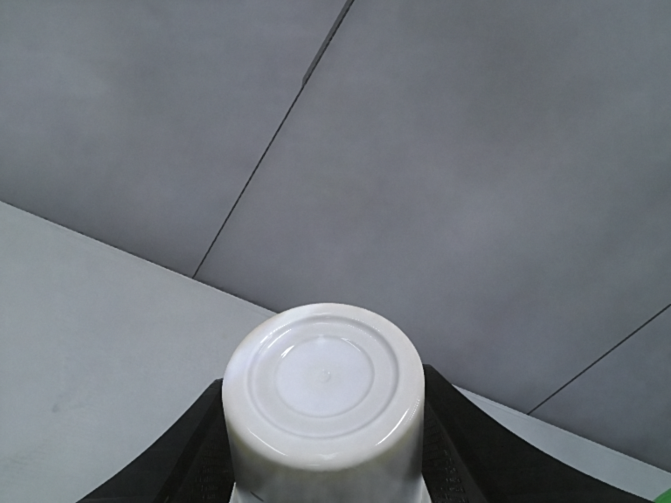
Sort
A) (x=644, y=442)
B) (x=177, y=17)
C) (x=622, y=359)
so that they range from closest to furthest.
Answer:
(x=177, y=17) → (x=622, y=359) → (x=644, y=442)

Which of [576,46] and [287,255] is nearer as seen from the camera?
[576,46]

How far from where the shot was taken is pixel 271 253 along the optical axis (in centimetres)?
34.9

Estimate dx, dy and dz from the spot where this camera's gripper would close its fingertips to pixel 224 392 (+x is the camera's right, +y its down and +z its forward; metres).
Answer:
(-0.022, -0.011, -0.027)

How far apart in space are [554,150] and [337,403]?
0.966 feet

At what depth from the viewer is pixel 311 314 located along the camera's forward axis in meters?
0.116

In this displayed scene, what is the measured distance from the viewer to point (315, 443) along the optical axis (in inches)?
3.36

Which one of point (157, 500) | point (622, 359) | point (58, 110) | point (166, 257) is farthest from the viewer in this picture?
point (622, 359)

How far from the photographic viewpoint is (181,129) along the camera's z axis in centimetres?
28.5

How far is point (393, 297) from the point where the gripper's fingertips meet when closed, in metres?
0.265

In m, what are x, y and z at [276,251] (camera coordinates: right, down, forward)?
(-0.048, 0.000, 0.348)

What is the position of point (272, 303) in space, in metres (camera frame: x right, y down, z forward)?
(-0.056, 0.046, 0.377)

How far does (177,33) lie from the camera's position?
10.01 inches

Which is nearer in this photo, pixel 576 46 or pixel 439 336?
pixel 576 46

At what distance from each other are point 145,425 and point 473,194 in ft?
0.893

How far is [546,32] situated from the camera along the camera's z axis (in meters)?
0.271

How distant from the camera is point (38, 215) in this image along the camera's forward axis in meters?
0.312

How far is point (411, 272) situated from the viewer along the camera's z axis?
0.369 meters

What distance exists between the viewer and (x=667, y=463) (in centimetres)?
58.2

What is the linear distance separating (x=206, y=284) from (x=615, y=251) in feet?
1.163

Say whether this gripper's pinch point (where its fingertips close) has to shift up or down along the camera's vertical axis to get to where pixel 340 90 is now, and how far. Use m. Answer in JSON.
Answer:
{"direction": "up", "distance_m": 0.149}

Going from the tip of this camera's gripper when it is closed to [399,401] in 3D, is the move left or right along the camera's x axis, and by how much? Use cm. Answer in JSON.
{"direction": "right", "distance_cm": 1.7}

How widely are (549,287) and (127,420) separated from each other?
0.352m

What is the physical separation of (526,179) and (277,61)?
203mm

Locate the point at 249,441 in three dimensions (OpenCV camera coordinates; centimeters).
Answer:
(-1.8, 3.9, 8.7)

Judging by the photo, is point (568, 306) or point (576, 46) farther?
point (568, 306)
